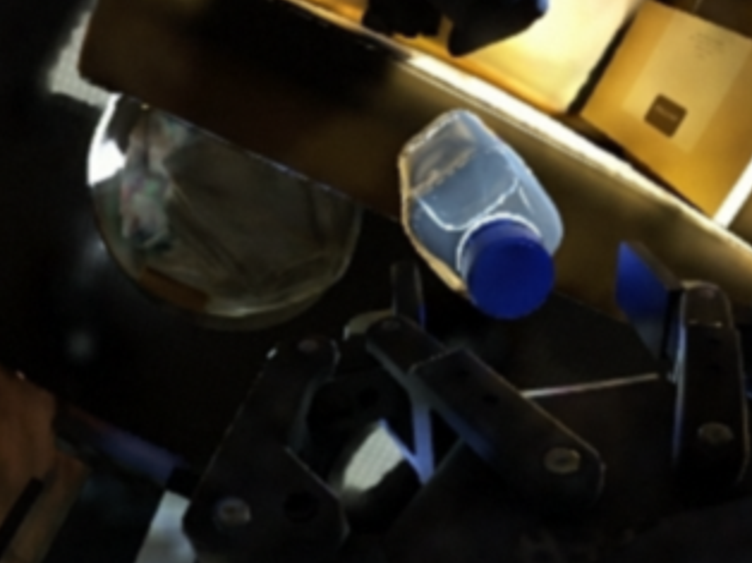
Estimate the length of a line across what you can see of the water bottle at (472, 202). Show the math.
Actual size: about 5.5 cm
Endpoints: (414, 245), (524, 165)
Size in the image = sqrt((524 - 414)^2 + (245 - 165)^2) = 136 px
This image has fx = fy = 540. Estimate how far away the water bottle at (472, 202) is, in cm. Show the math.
Depth = focal length * actual size / size in the image = 540 * 5.5 / 136 = 21.8 cm
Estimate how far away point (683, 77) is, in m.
0.482
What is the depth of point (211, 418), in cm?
124.4
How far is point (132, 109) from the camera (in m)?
0.739
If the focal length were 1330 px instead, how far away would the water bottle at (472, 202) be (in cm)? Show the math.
Depth = focal length * actual size / size in the image = 1330 * 5.5 / 136 = 53.8 cm
